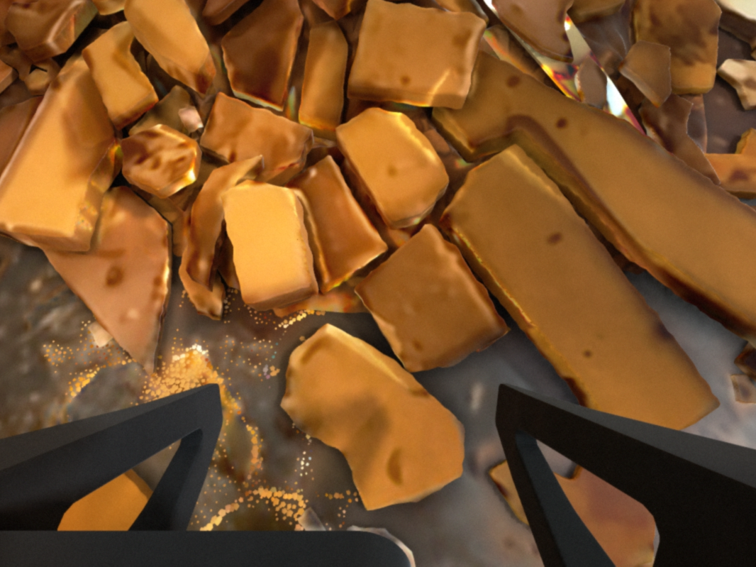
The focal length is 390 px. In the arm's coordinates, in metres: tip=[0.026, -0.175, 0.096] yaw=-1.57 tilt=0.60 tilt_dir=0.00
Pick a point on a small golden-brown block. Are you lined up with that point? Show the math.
Small golden-brown block: pixel (421, 181)
Spot straight below the gripper: (359, 403)
Gap right in the image ~ 0.026 m
Gap up in the image ~ 0.087 m
Image right, in the arm's axes = (cos(yaw), sin(yaw)) = (cos(-1.57), sin(-1.57)) = (0.001, -1.000)
Image up, in the arm's axes = (-sin(yaw), cos(yaw)) = (1.000, 0.001)
Move = gap right * image right + gap up * image up = 0.026 * (0.001, -1.000) + 0.087 * (1.000, 0.001) = (0.087, -0.026) m
Goal = tip + move = (0.026, -0.175) + (0.087, -0.026) = (0.113, -0.201) m
Distance to move = sqrt(0.087**2 + (-0.026)**2) = 0.091 m
Lined up (within 0.02 m)? 0.091 >= 0.02, so no
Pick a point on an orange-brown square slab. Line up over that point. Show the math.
Orange-brown square slab: pixel (462, 316)
Spot straight below the gripper: (359, 403)
Gap right in the image ~ 0.040 m
Gap up in the image ~ 0.031 m
Image right, in the arm's axes = (cos(yaw), sin(yaw)) = (cos(-1.57), sin(-1.57)) = (0.001, -1.000)
Image up, in the arm's axes = (-sin(yaw), cos(yaw)) = (1.000, 0.001)
Move = gap right * image right + gap up * image up = 0.040 * (0.001, -1.000) + 0.031 * (1.000, 0.001) = (0.031, -0.040) m
Goal = tip + move = (0.026, -0.175) + (0.031, -0.040) = (0.057, -0.215) m
Distance to move = sqrt(0.031**2 + (-0.040)**2) = 0.051 m
Lined up before the move (within 0.02 m)? 0.051 >= 0.02, so no
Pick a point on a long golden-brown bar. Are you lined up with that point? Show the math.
Long golden-brown bar: pixel (692, 259)
Spot straight below the gripper: (359, 403)
Gap right in the image ~ 0.138 m
Gap up in the image ~ 0.056 m
Image right, in the arm's axes = (cos(yaw), sin(yaw)) = (cos(-1.57), sin(-1.57)) = (0.001, -1.000)
Image up, in the arm's axes = (-sin(yaw), cos(yaw)) = (1.000, 0.001)
Move = gap right * image right + gap up * image up = 0.138 * (0.001, -1.000) + 0.056 * (1.000, 0.001) = (0.056, -0.138) m
Goal = tip + move = (0.026, -0.175) + (0.056, -0.138) = (0.082, -0.313) m
Distance to move = sqrt(0.056**2 + (-0.138)**2) = 0.149 m
Lined up (within 0.02 m)? 0.149 >= 0.02, so no
